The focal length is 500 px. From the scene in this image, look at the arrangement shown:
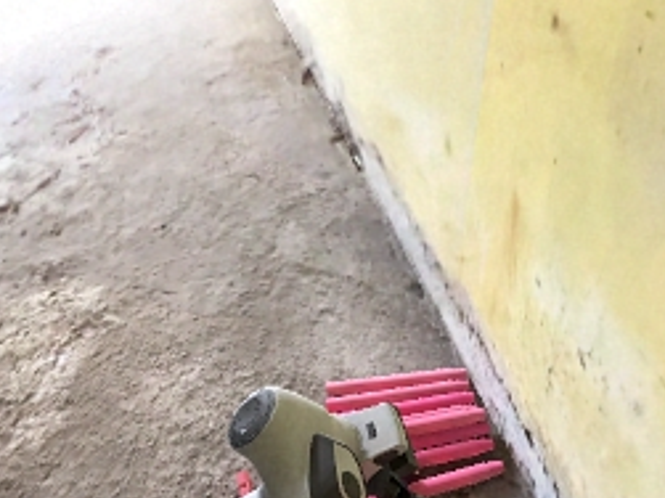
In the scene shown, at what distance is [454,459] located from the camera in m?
0.721

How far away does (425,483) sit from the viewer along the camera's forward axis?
0.688 m

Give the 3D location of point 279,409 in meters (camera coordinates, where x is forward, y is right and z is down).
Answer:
(0.482, -0.053, 0.180)

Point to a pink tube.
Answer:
(449, 388)

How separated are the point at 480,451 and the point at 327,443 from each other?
364mm

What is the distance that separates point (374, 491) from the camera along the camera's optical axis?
0.581 m

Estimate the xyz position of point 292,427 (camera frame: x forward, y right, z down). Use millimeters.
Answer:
(479, -40, 199)

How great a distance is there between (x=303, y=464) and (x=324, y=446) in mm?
30

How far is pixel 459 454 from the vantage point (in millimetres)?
718

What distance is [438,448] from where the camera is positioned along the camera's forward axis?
28.61 inches

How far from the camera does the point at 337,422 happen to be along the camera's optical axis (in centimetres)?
55.0

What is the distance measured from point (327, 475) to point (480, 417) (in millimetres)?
393

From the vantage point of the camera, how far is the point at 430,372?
2.737 ft

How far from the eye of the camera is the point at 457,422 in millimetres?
743
